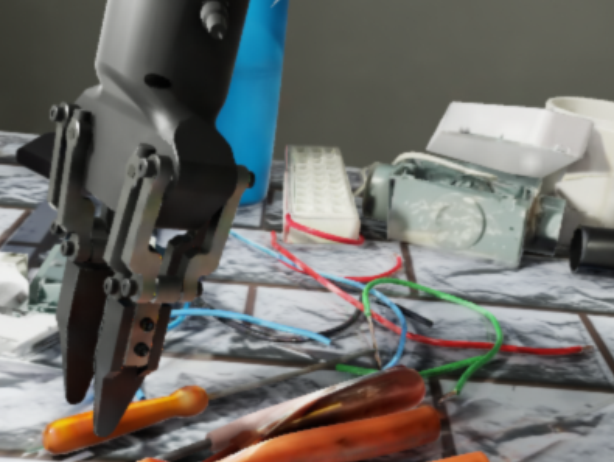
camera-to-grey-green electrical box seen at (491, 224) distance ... 594 mm
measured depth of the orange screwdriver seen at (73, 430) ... 364 mm
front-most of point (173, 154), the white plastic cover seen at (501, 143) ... Point (173, 154)
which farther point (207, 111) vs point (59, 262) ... Point (59, 262)
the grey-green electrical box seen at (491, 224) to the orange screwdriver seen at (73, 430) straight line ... 324 mm
